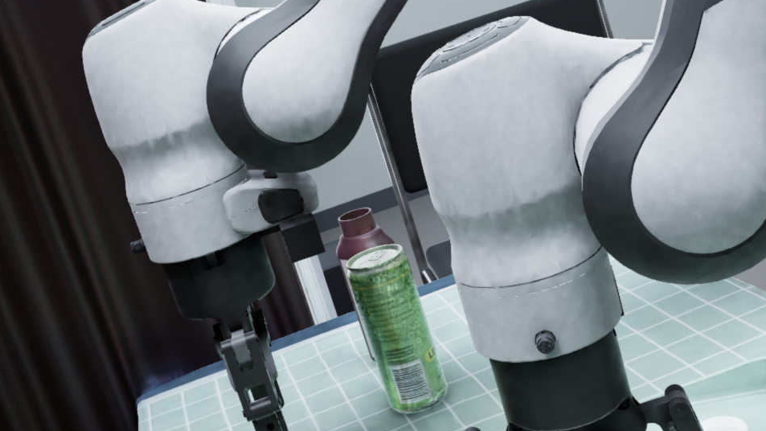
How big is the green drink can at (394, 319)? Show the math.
True size: about 15.5 cm
Edges: (371, 248), (424, 410)
Size in pixels = sqrt((424 - 371)^2 + (410 - 248)^2) = 170 px
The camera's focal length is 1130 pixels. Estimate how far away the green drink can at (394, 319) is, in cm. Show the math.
Depth = focal length * true size / size in pixels = 1130 * 15.5 / 170 = 103.0 cm
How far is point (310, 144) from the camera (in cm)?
69.7
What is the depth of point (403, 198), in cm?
226.6
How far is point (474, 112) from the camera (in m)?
0.584
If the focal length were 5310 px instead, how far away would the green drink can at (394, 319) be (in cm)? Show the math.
Depth = focal length * true size / size in pixels = 5310 * 15.5 / 170 = 484.1 cm
